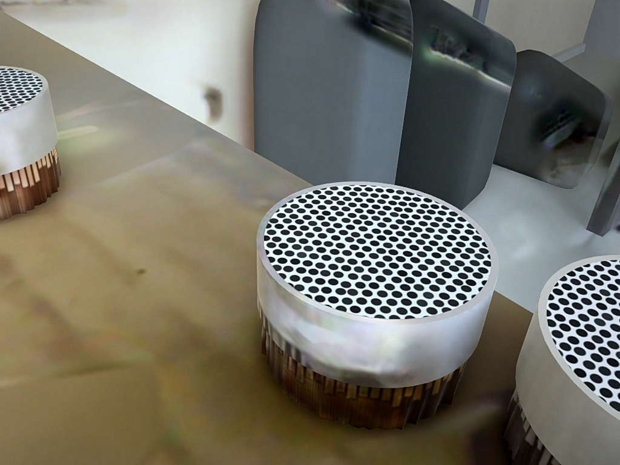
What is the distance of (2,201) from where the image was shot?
14.12 inches

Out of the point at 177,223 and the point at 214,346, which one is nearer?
the point at 214,346

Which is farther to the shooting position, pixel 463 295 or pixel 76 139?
pixel 76 139

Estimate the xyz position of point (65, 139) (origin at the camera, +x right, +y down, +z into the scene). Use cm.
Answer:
(-18.2, -6.9, 45.1)

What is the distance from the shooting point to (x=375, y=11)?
1.363m

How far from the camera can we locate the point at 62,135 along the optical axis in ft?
1.494

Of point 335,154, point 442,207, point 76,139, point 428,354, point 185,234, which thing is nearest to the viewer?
point 428,354

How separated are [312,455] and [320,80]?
1.348 meters

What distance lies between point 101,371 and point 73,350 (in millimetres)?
20

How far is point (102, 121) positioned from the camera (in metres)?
0.478

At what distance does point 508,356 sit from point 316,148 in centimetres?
136.0

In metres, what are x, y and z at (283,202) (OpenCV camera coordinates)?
(-0.012, -0.014, 0.278)

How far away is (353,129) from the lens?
4.980 ft

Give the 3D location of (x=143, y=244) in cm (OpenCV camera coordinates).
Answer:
(-9.7, 0.7, 35.1)

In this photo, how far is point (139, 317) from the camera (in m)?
0.303

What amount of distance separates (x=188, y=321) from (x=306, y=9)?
4.179 ft

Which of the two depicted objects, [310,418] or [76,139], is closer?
[310,418]

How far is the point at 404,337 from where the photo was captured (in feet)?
0.716

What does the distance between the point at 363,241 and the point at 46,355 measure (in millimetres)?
156

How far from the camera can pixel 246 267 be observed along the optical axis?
0.338 m

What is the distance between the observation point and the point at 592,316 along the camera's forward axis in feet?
0.721

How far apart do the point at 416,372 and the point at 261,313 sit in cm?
7.0

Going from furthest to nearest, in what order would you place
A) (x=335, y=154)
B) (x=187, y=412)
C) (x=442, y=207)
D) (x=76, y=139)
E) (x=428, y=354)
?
1. (x=335, y=154)
2. (x=76, y=139)
3. (x=442, y=207)
4. (x=187, y=412)
5. (x=428, y=354)
